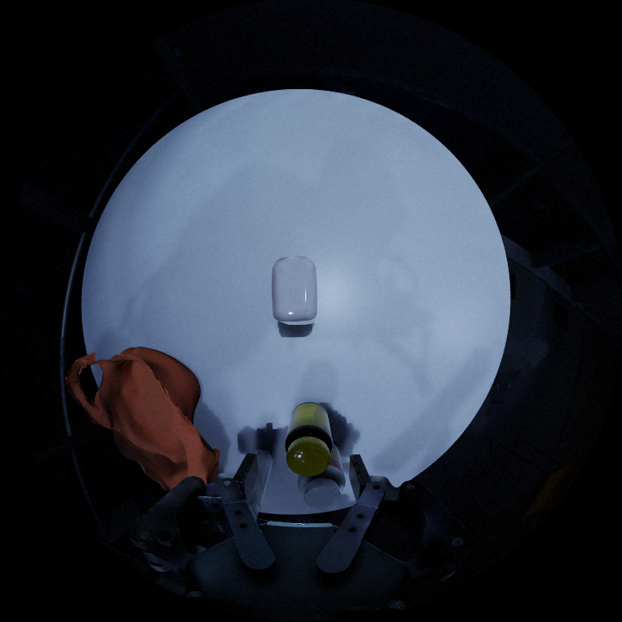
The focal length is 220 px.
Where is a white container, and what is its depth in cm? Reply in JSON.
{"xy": [292, 300], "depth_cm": 18.6}
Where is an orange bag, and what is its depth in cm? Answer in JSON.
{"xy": [129, 406], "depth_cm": 24.9}
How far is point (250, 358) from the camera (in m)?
0.28
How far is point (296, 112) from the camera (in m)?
0.32
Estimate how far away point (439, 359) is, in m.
0.28
